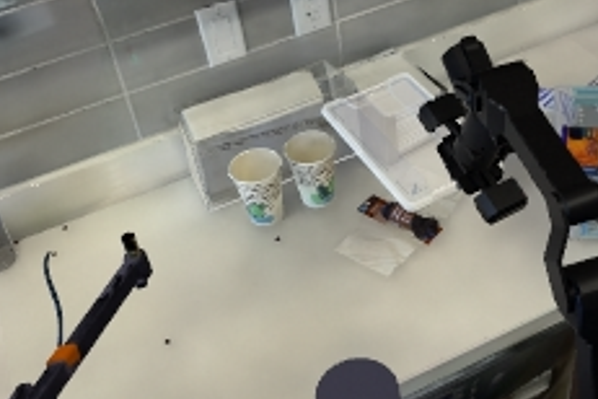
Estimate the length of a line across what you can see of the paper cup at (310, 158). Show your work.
True size ≈ 13.3 cm
Edges: (310, 129), (310, 206)
Apparent size = 206 - 129 = 77 px
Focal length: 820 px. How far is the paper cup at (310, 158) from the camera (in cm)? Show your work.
Distance = focal length · true size / apparent size = 820 · 13.3 / 77 = 141.6 cm
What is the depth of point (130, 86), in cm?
140.2
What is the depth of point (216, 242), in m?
1.401
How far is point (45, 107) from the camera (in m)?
1.356
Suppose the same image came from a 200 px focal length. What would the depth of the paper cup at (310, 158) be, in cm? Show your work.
Distance = focal length · true size / apparent size = 200 · 13.3 / 77 = 34.5 cm
